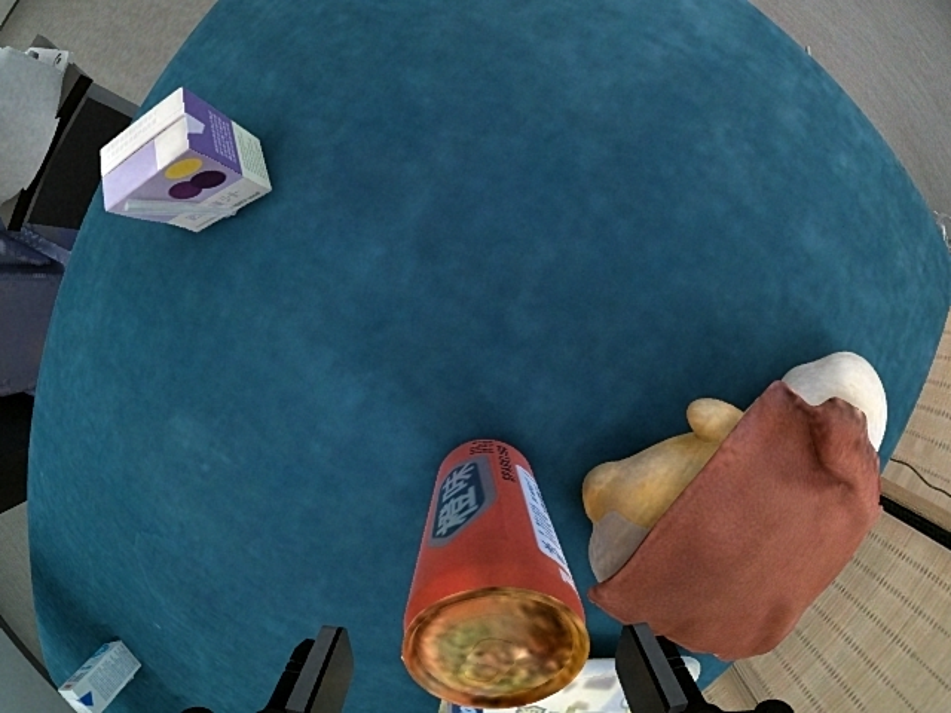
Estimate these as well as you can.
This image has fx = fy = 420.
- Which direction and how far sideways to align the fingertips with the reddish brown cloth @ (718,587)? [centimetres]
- That's 11.1 centimetres right.
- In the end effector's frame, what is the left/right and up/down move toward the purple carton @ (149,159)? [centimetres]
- It's 15.9 centimetres left and 18.0 centimetres up in the gripper's frame.
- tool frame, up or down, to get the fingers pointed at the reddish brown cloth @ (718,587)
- It's down.
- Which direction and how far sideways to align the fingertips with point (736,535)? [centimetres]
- That's 11.5 centimetres right.
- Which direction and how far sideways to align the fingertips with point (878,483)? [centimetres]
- That's 23.3 centimetres right.
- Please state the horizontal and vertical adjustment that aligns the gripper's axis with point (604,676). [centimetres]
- The sideways and vertical offset from the gripper's axis to point (604,676) is 8.7 centimetres right and 14.7 centimetres down.
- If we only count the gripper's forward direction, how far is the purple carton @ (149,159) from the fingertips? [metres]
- Roughly 0.052 metres.
